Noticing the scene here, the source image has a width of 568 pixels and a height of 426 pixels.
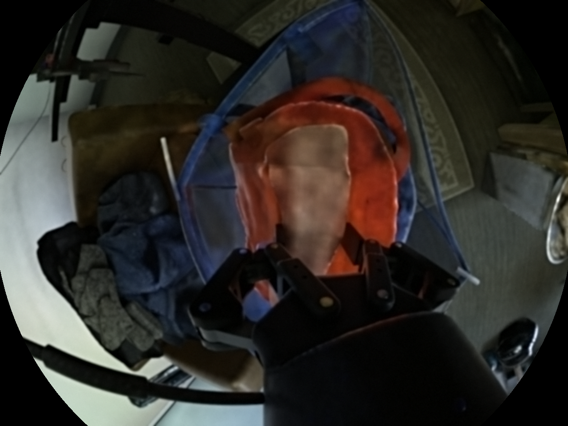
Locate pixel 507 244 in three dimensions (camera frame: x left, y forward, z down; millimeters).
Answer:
(-1027, 489, 146)

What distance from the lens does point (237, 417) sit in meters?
0.769

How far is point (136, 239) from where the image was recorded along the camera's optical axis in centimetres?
34.6

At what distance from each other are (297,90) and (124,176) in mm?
430

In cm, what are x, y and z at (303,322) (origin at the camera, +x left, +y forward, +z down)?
(-0.7, 6.9, 4.3)

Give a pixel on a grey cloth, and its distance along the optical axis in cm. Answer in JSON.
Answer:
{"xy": [95, 290], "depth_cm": 23.4}

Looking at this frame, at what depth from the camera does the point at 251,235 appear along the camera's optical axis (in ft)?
0.749

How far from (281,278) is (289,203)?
0.211 feet

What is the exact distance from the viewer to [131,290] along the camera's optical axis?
329 mm

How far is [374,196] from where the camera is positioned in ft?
0.545

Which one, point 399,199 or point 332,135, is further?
point 399,199

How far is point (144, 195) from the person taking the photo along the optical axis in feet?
1.338

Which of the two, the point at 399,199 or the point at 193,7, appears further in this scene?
the point at 193,7

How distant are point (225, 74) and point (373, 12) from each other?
0.828 m

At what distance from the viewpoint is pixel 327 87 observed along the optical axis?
0.177m

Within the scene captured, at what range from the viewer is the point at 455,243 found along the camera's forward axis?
0.140 m

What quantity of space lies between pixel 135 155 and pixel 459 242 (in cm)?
118.2
